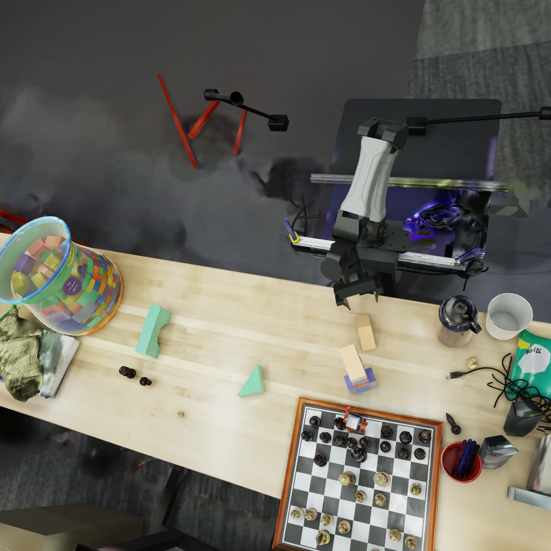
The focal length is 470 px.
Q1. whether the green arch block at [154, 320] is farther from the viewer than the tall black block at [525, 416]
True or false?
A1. True.

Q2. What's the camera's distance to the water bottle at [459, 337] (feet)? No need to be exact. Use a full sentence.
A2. The estimated depth of the water bottle at [459, 337] from the camera is 4 feet.

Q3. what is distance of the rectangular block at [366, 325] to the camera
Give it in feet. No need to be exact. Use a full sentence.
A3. In this image, the depth of the rectangular block at [366, 325] is roughly 4 feet.

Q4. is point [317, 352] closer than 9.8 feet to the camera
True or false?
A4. True.

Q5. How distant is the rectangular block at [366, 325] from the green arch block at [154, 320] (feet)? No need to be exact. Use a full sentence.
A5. From the green arch block at [154, 320] to the rectangular block at [366, 325] it is 2 feet.

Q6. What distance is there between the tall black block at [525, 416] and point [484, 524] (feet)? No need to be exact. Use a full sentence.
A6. Measured point to point, the tall black block at [525, 416] and point [484, 524] are 1 foot apart.

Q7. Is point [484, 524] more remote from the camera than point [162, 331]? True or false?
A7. False.

